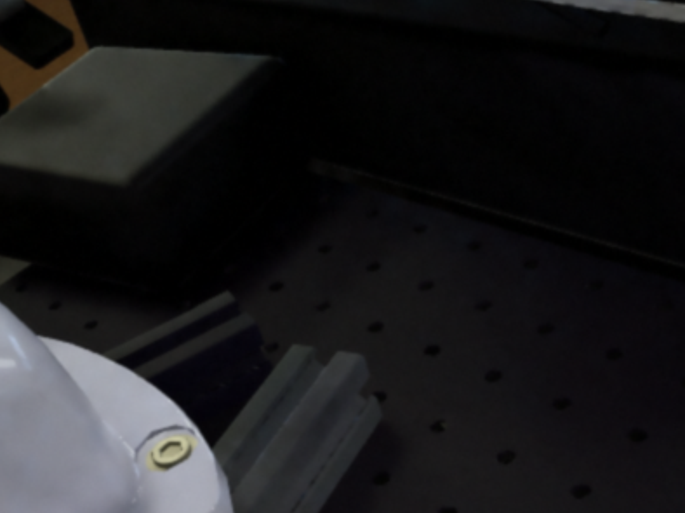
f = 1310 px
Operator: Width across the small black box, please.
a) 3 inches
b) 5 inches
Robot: b)
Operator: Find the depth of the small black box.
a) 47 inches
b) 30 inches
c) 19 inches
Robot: c)
